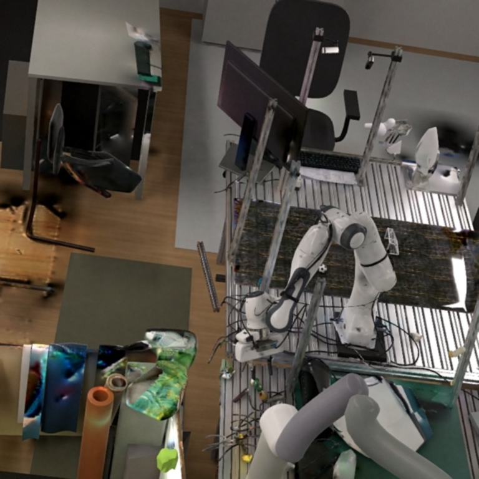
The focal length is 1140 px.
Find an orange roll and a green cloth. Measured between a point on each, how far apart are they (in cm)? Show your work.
Orange roll: pixel (97, 406), depth ≈ 439.6 cm
Green cloth: pixel (170, 383), depth ≈ 454.4 cm
Gap across the image ≈ 28.3 cm
Depth gap = 454.4 - 439.6 = 14.8 cm
Distance = sqrt(gap across the image^2 + depth gap^2) = sqrt(28.3^2 + 14.8^2) = 31.9 cm
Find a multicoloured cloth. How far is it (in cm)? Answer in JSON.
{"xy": [31, 418], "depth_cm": 472.9}
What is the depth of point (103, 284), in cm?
578.0
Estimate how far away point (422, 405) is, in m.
4.526
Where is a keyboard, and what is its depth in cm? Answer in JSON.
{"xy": [307, 158], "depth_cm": 561.0}
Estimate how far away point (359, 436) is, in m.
3.467
